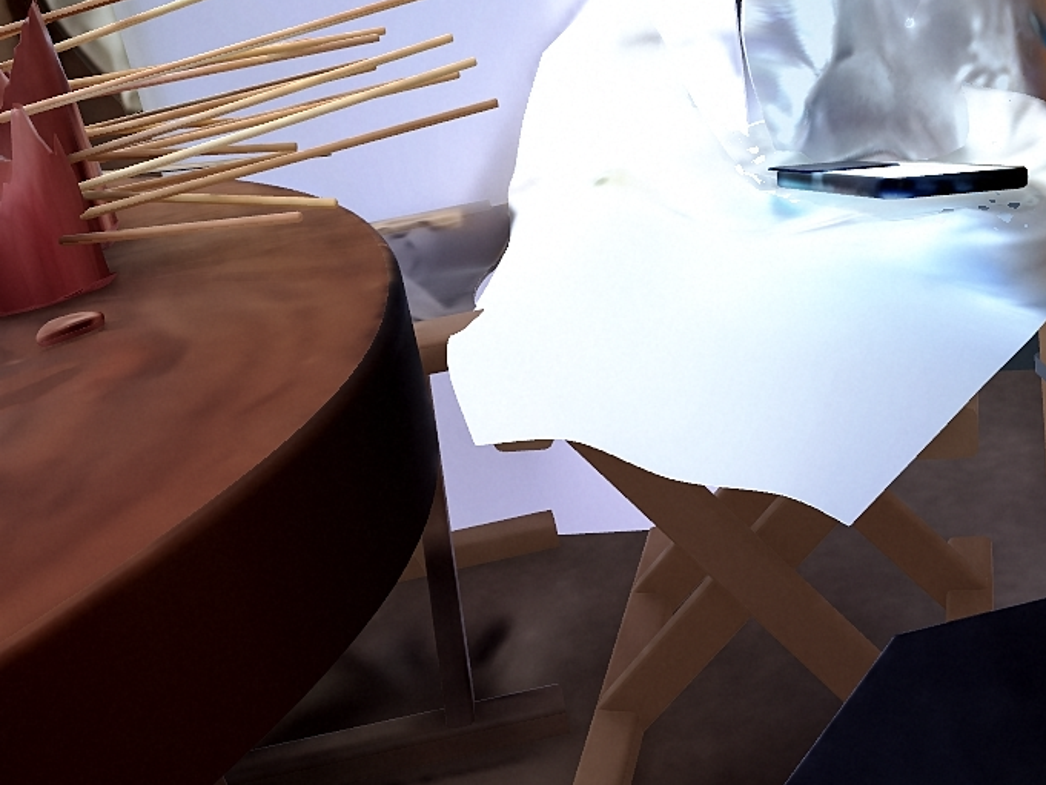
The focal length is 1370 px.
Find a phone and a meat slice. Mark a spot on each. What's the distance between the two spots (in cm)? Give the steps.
Phone: pixel (903, 175), depth ≈ 67.7 cm
Meat slice: pixel (86, 321), depth ≈ 34.6 cm
Difference in the image plane ≈ 29.7 cm
Depth difference = 67.7 - 34.6 = 33.1 cm
Straight-line distance = sqrt(difference in the image plane^2 + depth difference^2) = sqrt(29.7^2 + 33.1^2) = 44.5 cm
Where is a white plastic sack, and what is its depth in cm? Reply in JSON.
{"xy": [650, 280], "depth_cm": 64.9}
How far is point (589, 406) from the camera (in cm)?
54.6
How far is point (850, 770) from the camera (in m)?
0.318
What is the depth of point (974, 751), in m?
0.317
